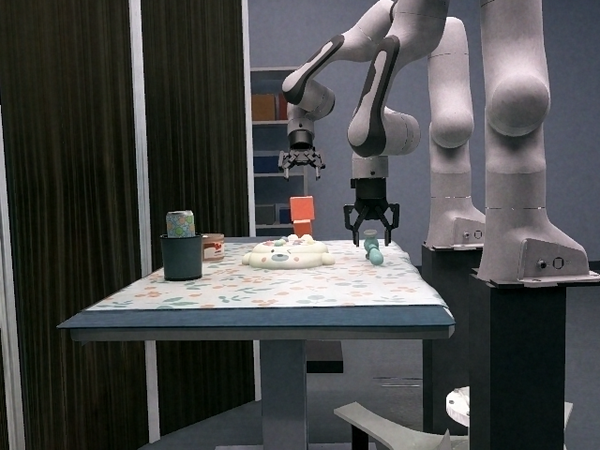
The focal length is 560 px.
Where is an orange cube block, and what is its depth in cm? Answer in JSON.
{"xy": [297, 204], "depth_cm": 164.9}
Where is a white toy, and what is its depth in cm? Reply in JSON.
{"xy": [275, 255], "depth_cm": 130.2}
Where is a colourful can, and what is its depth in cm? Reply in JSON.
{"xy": [182, 225], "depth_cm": 117.4}
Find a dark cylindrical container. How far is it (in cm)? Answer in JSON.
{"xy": [177, 257], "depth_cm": 117.1}
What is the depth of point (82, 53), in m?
1.714
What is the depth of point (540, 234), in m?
1.050
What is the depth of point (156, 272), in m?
1.306
